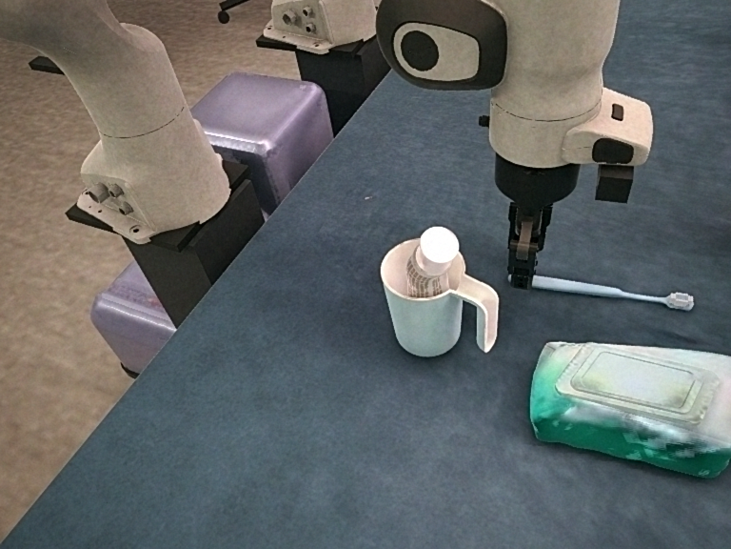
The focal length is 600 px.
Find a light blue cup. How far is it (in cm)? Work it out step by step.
Position in the image: (442, 326)
Opposite edges: (387, 300), (495, 292)
Size in pixels = sqrt((495 - 387)^2 + (300 - 292)^2) = 108 px
Actual size: about 10.0 cm
Depth = focal length * actual size / size in pixels = 600 * 10.0 / 108 = 55.6 cm
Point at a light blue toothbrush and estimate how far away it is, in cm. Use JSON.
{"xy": [570, 287], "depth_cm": 64.8}
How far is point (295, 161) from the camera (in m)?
0.995
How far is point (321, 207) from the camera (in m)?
0.802
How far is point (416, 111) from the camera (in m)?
0.923
